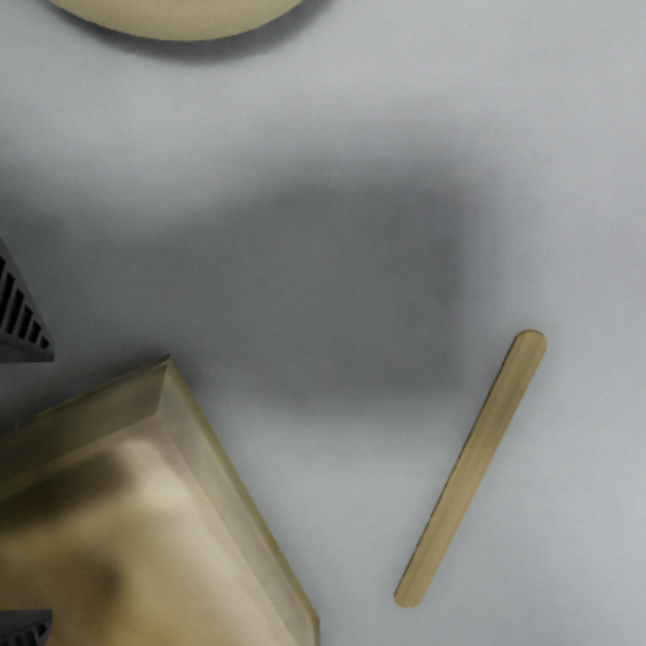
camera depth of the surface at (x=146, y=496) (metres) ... 0.259
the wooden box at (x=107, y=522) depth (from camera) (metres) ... 0.263
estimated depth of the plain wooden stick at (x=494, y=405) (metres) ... 0.281
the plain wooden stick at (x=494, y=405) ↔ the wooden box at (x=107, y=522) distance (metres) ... 0.114
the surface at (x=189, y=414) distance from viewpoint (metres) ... 0.269
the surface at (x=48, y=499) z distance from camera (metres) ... 0.258
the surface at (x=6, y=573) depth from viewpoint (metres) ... 0.271
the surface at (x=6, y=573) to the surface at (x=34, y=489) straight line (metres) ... 0.032
